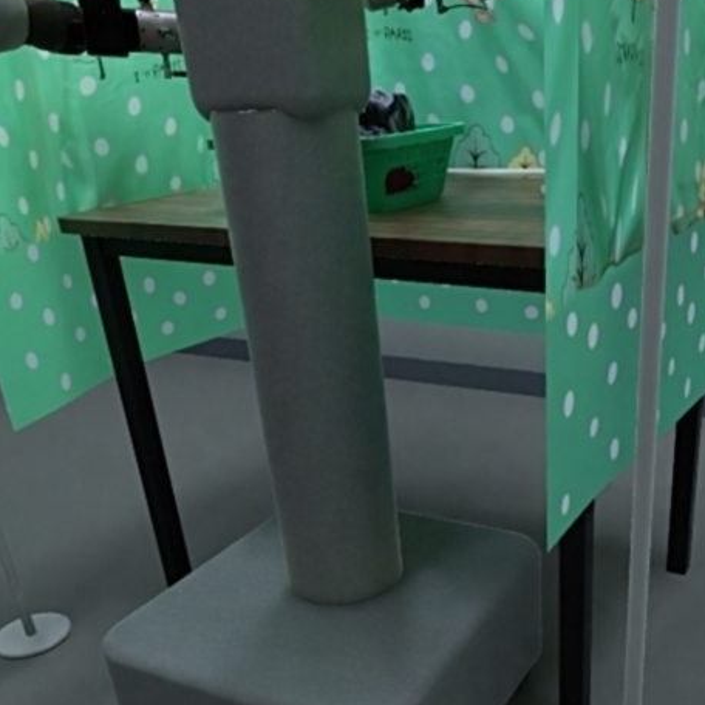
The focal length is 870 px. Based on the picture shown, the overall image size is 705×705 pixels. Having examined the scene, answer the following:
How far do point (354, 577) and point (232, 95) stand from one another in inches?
24.06

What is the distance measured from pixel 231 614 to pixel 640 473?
0.64 m

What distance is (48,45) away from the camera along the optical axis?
1.31 meters

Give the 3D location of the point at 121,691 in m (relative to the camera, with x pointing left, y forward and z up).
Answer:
(0.315, 1.165, -0.463)

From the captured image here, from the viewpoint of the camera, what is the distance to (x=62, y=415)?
115.85 inches

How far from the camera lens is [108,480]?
239.5 cm

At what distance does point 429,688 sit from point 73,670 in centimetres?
83.5

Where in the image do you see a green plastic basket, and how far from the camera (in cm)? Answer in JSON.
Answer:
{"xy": [379, 153], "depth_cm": 133.8}

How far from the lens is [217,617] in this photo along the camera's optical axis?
1201mm

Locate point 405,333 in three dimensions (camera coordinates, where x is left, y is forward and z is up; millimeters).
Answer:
(-181, 2916, 49)

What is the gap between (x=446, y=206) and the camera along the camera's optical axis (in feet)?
4.65

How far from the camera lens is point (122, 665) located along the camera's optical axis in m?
1.14

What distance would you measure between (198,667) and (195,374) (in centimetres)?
218.7

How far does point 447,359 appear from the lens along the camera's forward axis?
9.358 feet

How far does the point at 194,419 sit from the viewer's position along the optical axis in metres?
2.78
